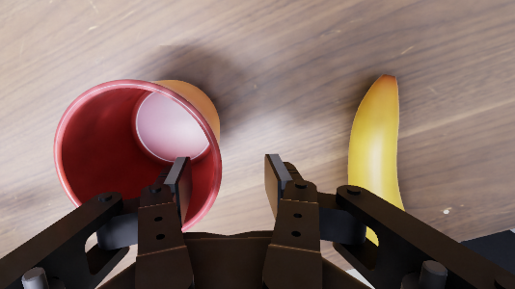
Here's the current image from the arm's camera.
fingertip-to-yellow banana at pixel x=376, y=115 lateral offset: 99 millimetres right
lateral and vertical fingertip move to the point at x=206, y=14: 16 millimetres left and 91 millimetres up
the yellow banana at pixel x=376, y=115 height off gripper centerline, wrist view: 24 millimetres up
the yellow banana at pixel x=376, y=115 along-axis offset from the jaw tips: 45 millimetres
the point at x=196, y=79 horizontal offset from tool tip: 25 millimetres left
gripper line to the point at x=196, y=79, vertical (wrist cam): 44 millimetres up
